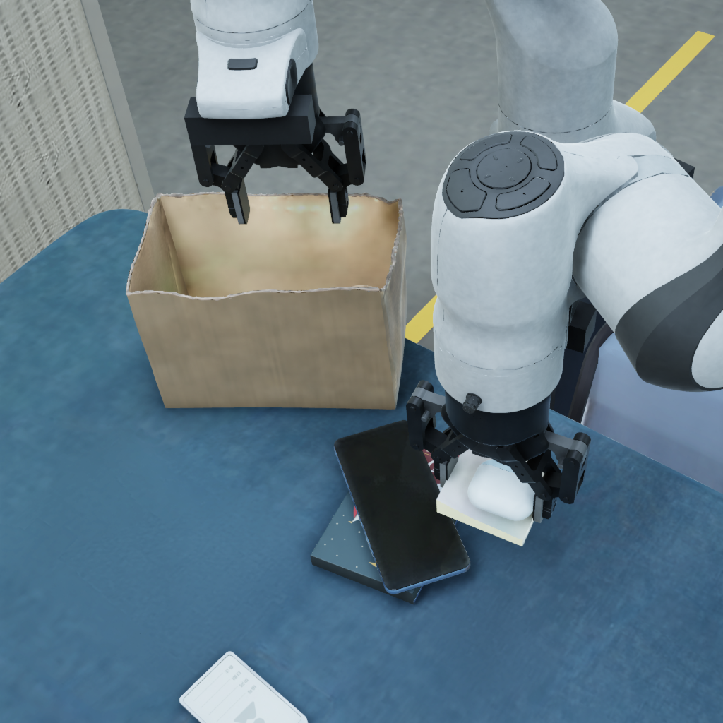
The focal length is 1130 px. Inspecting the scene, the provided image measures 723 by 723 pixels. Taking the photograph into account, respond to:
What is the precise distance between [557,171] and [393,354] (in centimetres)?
40.2

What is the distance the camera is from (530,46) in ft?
3.321

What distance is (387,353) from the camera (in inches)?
39.70

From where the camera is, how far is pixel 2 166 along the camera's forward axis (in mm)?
1764

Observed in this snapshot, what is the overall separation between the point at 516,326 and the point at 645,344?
0.271 ft

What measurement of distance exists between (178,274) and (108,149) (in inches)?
36.62

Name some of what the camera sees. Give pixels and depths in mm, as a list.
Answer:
- black phone (395, 522): 955 mm
- brown cardboard box (217, 302): 971 mm

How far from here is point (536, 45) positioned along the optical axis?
1.011 meters

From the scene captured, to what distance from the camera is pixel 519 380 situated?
0.731 meters

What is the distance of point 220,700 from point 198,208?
0.451 metres

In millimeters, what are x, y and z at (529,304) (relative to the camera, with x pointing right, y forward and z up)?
(100, 678, 34)

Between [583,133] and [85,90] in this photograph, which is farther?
[85,90]

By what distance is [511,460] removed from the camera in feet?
2.722

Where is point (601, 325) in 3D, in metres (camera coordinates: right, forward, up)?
(0.273, 1.290, 0.041)

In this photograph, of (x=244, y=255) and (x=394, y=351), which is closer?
(x=394, y=351)

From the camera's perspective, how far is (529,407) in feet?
2.483

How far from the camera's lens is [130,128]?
78.78 inches

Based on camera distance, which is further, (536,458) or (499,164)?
(536,458)
